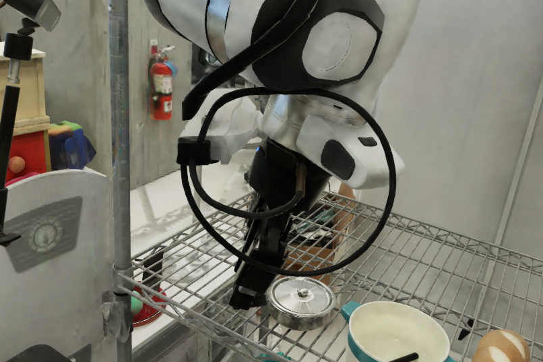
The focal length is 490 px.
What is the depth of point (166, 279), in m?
0.787
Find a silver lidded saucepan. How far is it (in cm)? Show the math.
Pixel: (285, 290)
Edges: (268, 295), (335, 298)
Size in pixels = √((335 − 268)² + (298 − 295)²) = 67 px
Real size ≈ 9.8 cm
Distance = focal length × real size / size in pixels = 490 × 9.8 / 67 = 71.7 cm
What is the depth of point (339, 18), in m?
0.299
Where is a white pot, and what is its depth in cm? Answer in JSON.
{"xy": [374, 335], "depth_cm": 68.8}
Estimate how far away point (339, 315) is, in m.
1.884
